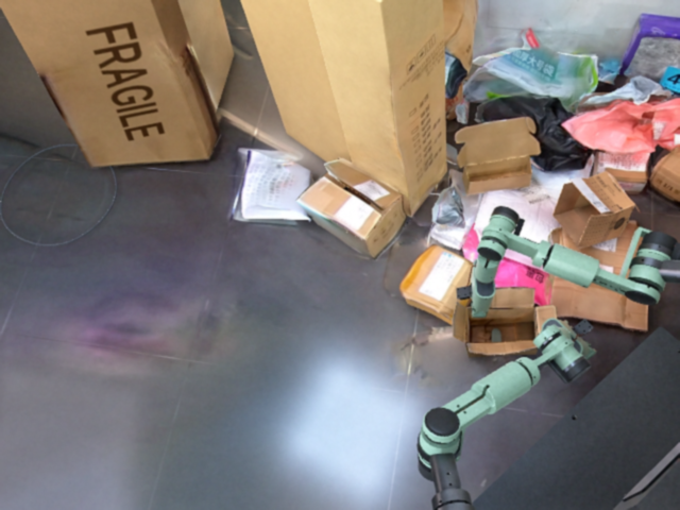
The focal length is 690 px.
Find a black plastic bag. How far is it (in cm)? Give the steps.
Pixel: (555, 152)
Edge pixels: (499, 96), (587, 163)
Size in pixels = sqrt((587 - 499)**2 + (163 - 96)**2) = 111 px
Real size ~ 30.8 cm
Depth = focal length * real size / size in pixels = 690 * 30.8 / 111 = 191.5 cm
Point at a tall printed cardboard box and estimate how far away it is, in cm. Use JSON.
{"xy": [397, 79], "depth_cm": 144.3}
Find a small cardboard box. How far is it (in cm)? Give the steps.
Pixel: (377, 216)
Edge pixels: (316, 179), (399, 236)
Size in pixels = sqrt((399 - 316)**2 + (236 - 179)**2) = 101 px
Real size ~ 28.2 cm
Depth = focal length * real size / size in pixels = 690 * 28.2 / 101 = 192.7 cm
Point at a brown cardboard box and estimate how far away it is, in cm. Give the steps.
Pixel: (595, 230)
Edge pixels: (565, 231), (621, 187)
Size in pixels = sqrt((621 - 565)**2 + (231 - 187)**2) = 71 px
Real size ~ 17.9 cm
Depth = focal length * real size / size in pixels = 690 * 17.9 / 71 = 174.0 cm
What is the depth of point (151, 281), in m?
2.02
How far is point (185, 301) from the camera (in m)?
1.97
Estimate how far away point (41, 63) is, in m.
1.90
